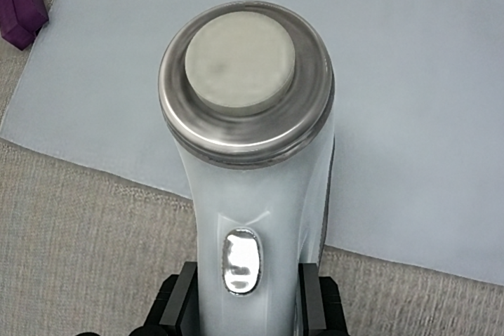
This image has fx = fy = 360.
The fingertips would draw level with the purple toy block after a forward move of 16 cm.
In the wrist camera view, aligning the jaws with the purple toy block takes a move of 21 cm left and 13 cm up.
